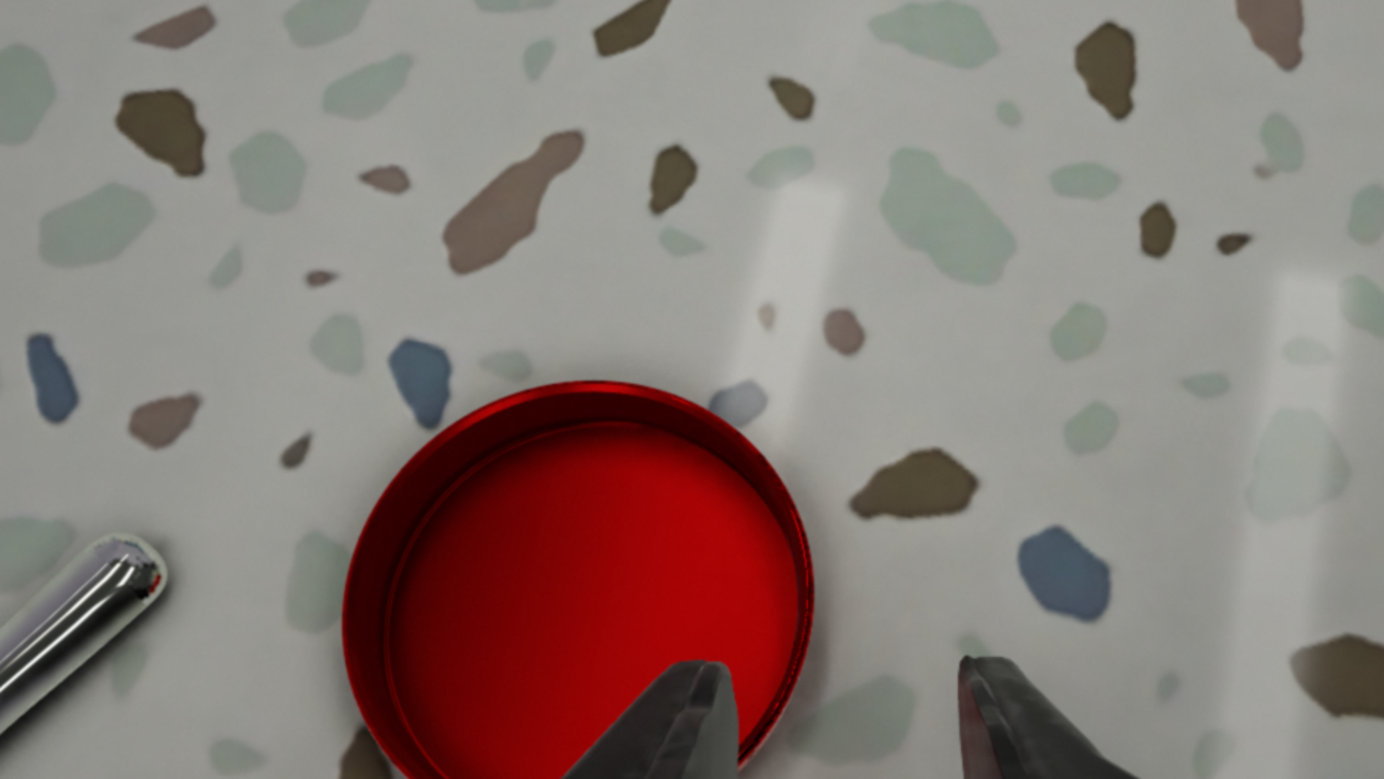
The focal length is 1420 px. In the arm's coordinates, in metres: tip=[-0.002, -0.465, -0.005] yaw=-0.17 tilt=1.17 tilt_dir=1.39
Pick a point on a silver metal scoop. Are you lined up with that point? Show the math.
Silver metal scoop: pixel (47, 641)
Where the gripper would land, going straight down: (846, 737)
Gap right in the picture ≈ -0.111 m
Gap up in the picture ≈ 0.021 m
Picture right, in the arm's axes = (cos(yaw), sin(yaw)) = (cos(-0.17), sin(-0.17)) = (0.986, -0.169)
Picture up, in the arm's axes = (-sin(yaw), cos(yaw)) = (0.169, 0.986)
Move = gap right × picture right + gap up × picture up = -0.111 × (0.986, -0.169) + 0.021 × (0.169, 0.986) = (-0.106, 0.039) m
Goal = tip + move = (-0.002, -0.465) + (-0.106, 0.039) = (-0.108, -0.426) m
Distance to move = √((-0.106)² + 0.039²) = 0.113 m
Lined up (within 0.02 m)? 0.113 ≥ 0.02, so no
